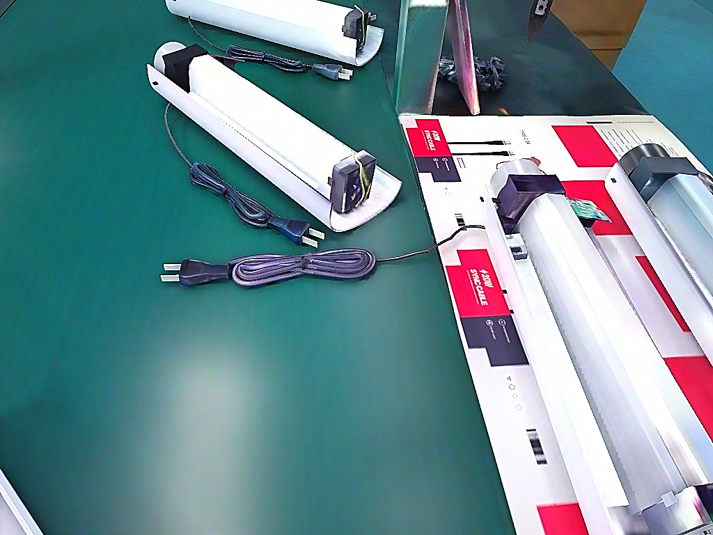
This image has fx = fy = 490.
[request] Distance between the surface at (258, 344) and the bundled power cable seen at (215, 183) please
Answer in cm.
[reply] Looks like 19.7 centimetres.
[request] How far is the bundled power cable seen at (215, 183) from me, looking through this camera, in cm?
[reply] Its depth is about 50.8 centimetres.
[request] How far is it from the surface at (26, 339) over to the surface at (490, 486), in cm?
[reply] ~36.7 centimetres
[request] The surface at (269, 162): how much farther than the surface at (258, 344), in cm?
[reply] About 8.5 centimetres further away.
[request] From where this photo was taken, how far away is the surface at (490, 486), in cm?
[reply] Around 33.2 centimetres.
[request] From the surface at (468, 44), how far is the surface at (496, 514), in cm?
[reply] It comes to 48.5 centimetres.
